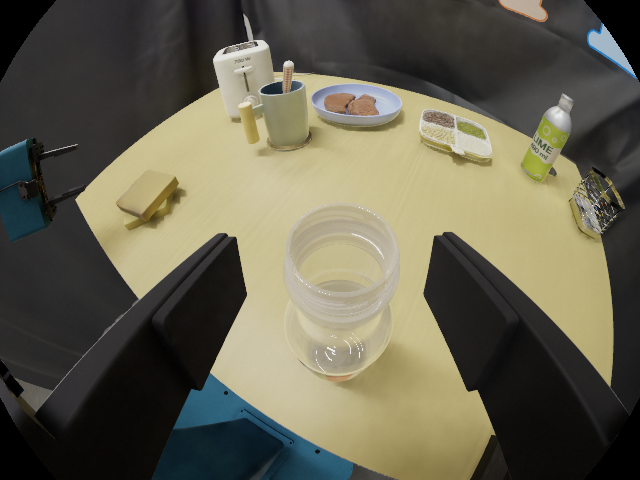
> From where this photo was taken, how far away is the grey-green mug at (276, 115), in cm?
Approx. 37.4 cm
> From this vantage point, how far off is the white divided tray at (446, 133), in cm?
Approx. 42.1 cm
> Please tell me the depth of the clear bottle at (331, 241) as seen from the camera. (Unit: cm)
Approx. 9.1 cm
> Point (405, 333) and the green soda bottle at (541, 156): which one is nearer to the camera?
Point (405, 333)
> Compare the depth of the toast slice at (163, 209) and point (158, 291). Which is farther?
The toast slice at (163, 209)
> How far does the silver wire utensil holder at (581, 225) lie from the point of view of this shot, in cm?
Approx. 27.7 cm
